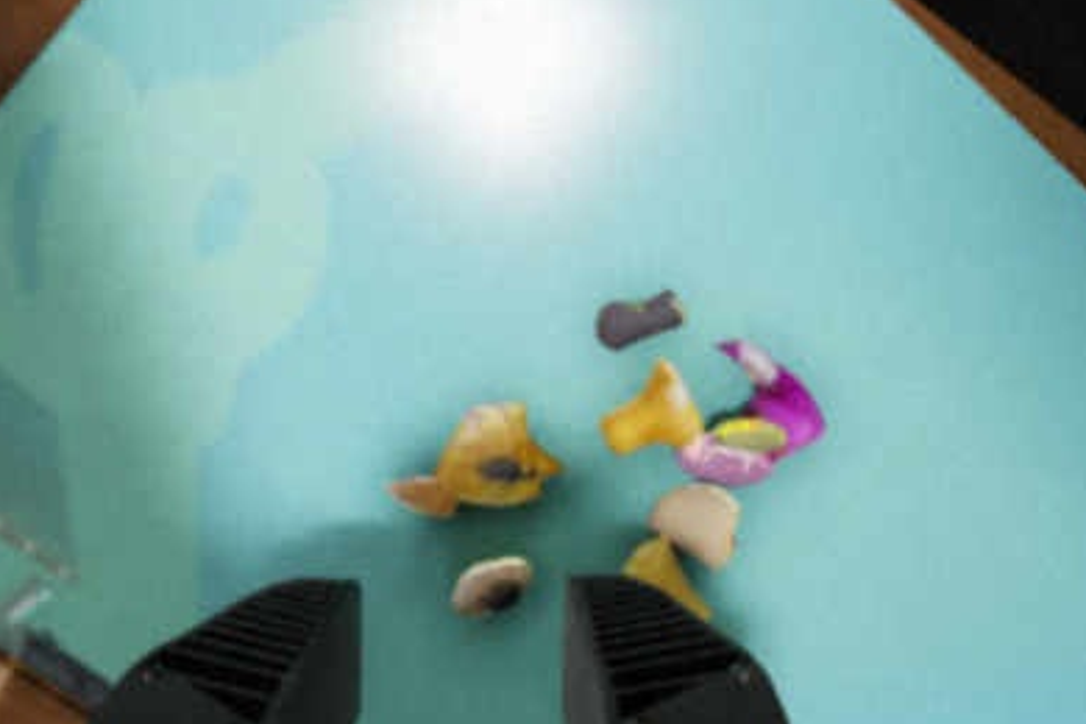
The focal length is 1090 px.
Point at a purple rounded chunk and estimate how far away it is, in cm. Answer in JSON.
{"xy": [742, 452], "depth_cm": 21.6}
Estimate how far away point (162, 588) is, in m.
0.231
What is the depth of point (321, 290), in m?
0.222
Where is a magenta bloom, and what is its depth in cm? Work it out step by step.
Location: (803, 413)
Edges: (732, 340), (804, 447)
Apparent size = √((804 - 732)² + (447 - 340)²) = 129 px
True size ≈ 2.5 cm
Distance from the camera = focal length · true size / apparent size = 1090 · 2.5 / 129 = 21.1 cm
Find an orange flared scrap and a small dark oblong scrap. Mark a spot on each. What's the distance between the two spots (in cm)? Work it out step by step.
Orange flared scrap: pixel (625, 433), depth ≈ 21.6 cm
Small dark oblong scrap: pixel (619, 316), depth ≈ 21.6 cm
Difference across the image ≈ 2.3 cm
Depth difference = 21.6 - 21.6 = 0.0 cm
Distance = √(difference across the image² + depth difference²) = √(2.3² + 0.0²) = 2.3 cm
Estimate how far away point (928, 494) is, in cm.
22.8
